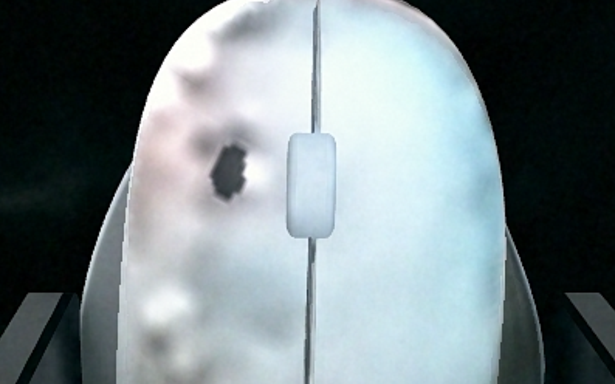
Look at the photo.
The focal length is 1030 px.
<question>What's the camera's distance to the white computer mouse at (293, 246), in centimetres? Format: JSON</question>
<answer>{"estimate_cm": 12.5}</answer>
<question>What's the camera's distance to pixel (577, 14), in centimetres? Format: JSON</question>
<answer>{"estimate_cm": 15.8}</answer>
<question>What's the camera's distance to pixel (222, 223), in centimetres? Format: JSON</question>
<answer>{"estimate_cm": 12.6}</answer>
